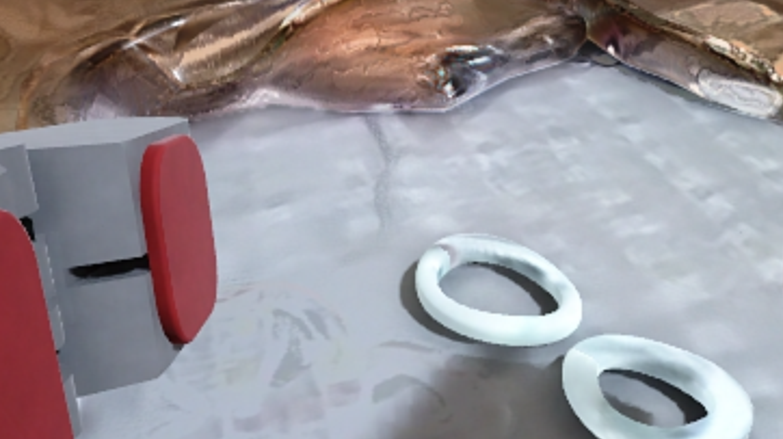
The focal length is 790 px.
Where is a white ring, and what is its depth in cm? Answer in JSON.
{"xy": [502, 325], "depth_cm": 20.1}
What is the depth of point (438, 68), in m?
0.319
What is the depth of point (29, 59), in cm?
28.5
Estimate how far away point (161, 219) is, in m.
0.112
